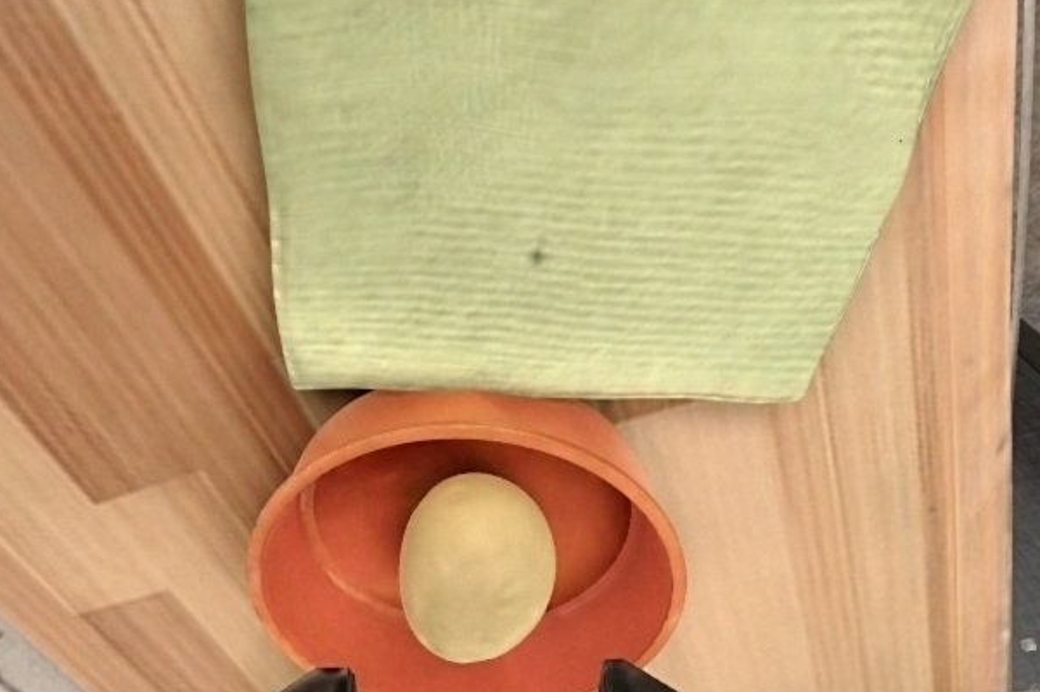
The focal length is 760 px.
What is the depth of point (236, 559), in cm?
18.8
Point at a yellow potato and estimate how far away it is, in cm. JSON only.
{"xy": [454, 551], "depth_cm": 14.0}
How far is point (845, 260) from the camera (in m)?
0.125
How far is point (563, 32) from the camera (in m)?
0.103
